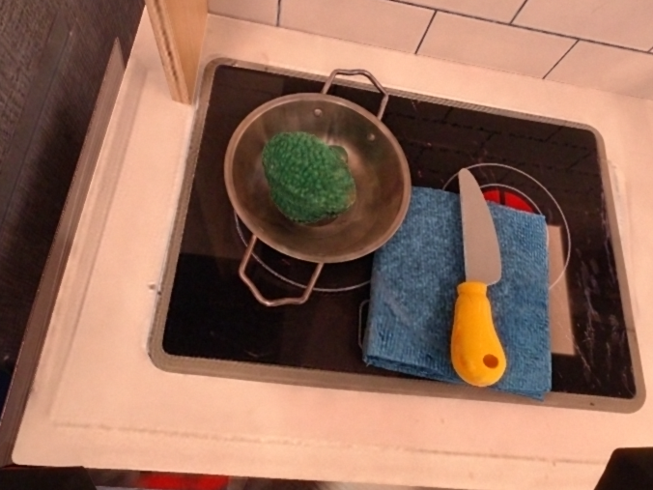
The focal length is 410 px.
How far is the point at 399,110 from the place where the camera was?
275 millimetres

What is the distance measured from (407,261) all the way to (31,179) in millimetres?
284

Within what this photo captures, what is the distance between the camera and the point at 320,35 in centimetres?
29.1

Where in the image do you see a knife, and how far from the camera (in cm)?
(478, 335), 20.0 cm

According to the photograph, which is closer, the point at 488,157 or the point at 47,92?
the point at 488,157

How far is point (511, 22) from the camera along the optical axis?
0.273 m

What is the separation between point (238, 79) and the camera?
0.858 feet

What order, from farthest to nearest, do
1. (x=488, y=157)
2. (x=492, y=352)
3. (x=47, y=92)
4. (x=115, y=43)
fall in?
(x=47, y=92) > (x=488, y=157) > (x=115, y=43) > (x=492, y=352)

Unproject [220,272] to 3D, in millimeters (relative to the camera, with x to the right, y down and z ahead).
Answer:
(-56, 15, 216)

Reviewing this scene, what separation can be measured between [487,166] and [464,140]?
2.3 centimetres

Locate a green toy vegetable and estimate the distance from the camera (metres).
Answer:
[306,166], 0.196 metres

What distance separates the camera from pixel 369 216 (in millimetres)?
233

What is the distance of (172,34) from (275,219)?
10.3 centimetres

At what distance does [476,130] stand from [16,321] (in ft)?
1.190

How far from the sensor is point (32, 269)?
1.040ft

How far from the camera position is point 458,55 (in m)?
0.299

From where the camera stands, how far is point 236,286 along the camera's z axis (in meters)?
0.215

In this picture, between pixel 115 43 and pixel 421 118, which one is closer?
pixel 115 43

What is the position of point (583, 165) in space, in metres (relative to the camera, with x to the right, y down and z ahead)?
(0.177, -0.053, 0.285)
